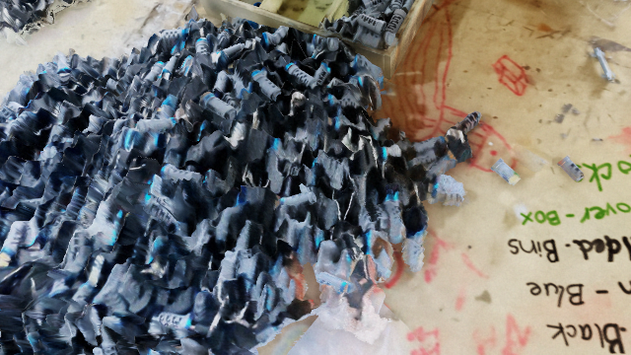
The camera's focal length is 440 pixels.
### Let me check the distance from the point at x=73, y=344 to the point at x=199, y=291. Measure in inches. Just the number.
4.5

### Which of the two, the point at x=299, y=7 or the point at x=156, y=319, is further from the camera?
point at x=299, y=7

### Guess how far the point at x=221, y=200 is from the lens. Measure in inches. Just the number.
15.2

